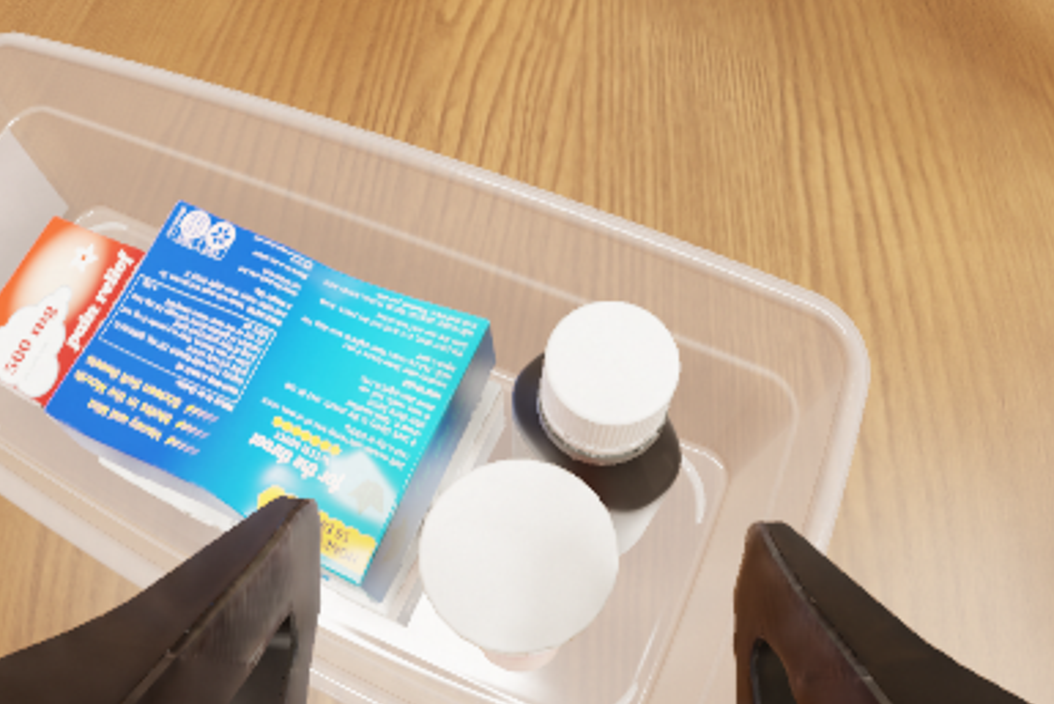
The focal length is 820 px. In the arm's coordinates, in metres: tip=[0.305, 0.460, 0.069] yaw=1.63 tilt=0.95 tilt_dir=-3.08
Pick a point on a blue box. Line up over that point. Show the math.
Blue box: pixel (379, 412)
Going straight down, the gripper lands at: (527, 589)
Error right in the image ≈ -0.041 m
Error up in the image ≈ 0.055 m
Image right, in the arm's axes = (cos(yaw), sin(yaw)) = (cos(1.63), sin(1.63)) = (-0.059, 0.998)
Image up, in the arm's axes = (-sin(yaw), cos(yaw)) = (-0.998, -0.059)
Move = error right · image right + error up · image up = -0.041 · (-0.059, 0.998) + 0.055 · (-0.998, -0.059) = (-0.052, -0.044) m
New position = tip + move = (0.305, 0.460) + (-0.052, -0.044) = (0.253, 0.416) m
Length of the move = √((-0.052)² + (-0.044)²) = 0.068 m
Lined up before moving (within 0.02 m)? 0.068 ≥ 0.02, so no
